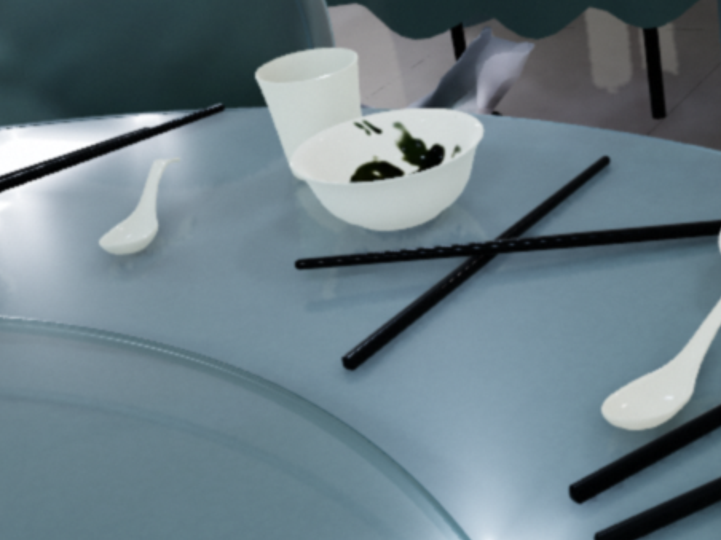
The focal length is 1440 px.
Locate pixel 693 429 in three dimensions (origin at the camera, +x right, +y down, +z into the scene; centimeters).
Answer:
(14.2, 6.8, 60.1)

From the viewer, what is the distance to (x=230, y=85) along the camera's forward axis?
4.357 ft

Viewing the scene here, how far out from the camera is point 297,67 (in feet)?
3.23

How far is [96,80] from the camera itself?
138.1cm

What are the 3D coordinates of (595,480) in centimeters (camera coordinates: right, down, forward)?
(9.6, 8.7, 58.1)

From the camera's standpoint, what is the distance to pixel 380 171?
92.2 cm

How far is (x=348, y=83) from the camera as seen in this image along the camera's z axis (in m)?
0.94

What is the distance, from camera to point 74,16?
137.4cm

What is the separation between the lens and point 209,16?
1.32 metres

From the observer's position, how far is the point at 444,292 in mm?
772

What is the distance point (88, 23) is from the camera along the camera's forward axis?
1.37 meters

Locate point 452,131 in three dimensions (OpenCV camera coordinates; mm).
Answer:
(58, -86, 901)
